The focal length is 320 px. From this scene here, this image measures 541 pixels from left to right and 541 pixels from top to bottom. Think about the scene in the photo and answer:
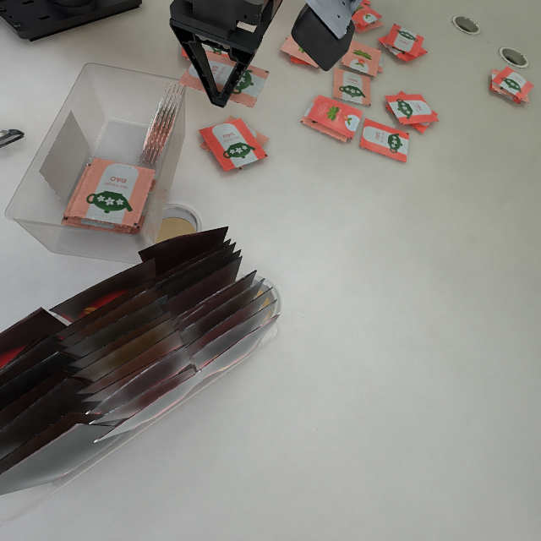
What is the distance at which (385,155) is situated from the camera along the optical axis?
0.474 meters

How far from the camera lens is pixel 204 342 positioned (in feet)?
0.800

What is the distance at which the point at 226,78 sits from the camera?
1.021ft

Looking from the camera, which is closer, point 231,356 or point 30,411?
point 30,411

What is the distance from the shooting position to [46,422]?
20.7 centimetres

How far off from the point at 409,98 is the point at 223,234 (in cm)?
45.8

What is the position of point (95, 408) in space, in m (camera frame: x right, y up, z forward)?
(-0.105, -0.083, 0.189)

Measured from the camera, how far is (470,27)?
0.709 metres

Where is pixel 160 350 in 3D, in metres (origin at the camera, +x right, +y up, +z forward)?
(-0.082, -0.060, 0.235)

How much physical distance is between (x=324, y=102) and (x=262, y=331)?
1.316 ft

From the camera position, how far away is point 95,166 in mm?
335

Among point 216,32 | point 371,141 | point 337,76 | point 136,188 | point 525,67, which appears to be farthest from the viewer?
point 525,67

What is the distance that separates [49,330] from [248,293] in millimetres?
151

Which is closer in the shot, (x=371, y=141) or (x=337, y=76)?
(x=371, y=141)

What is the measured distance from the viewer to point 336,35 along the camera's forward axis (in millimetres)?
231

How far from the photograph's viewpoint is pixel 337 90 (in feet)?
1.690

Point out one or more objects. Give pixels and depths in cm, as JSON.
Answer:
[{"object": "red tea packet", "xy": [236, 143], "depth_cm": 42.0}, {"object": "pink tea packet", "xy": [102, 182], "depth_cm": 32.7}]

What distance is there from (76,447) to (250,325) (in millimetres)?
141
